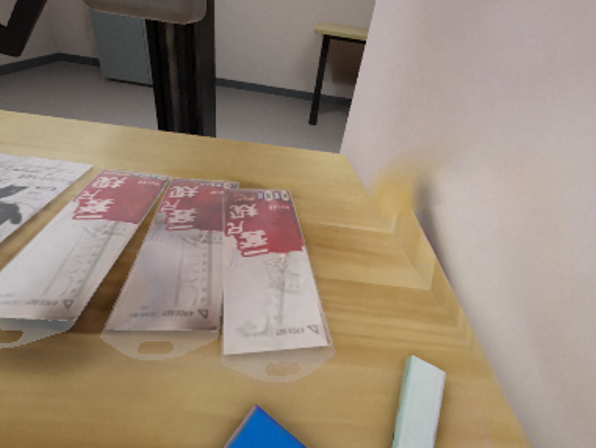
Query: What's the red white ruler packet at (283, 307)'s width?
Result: Approximately 8.2 centimetres
